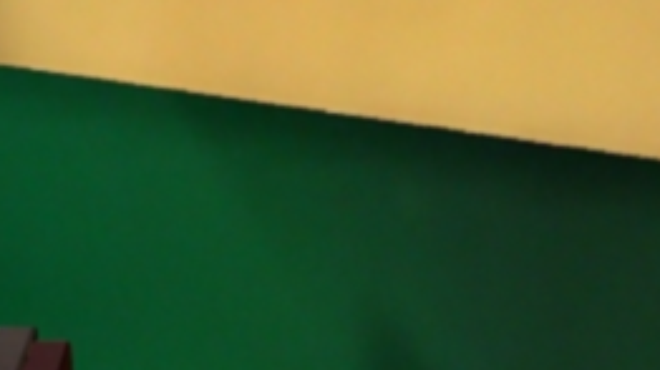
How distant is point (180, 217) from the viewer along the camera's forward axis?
0.30m

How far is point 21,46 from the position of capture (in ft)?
0.63

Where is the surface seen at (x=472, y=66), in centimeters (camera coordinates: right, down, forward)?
(1.3, -1.0, 15.6)

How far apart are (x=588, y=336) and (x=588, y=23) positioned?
11.7cm

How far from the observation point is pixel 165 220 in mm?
307

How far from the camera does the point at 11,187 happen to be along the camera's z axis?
330 mm

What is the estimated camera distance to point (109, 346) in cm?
32.2

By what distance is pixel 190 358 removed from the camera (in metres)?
0.31

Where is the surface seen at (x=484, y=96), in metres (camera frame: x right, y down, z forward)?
(0.014, -0.008, 0.156)

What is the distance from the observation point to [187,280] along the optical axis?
0.31m

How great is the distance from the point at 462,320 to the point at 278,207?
3.9 centimetres

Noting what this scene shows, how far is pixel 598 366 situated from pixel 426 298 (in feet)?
0.10

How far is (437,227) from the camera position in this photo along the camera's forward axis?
0.27 metres

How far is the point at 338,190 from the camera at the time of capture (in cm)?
28.2

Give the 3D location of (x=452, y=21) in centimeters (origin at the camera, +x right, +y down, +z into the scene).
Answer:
(1.1, -1.5, 15.7)
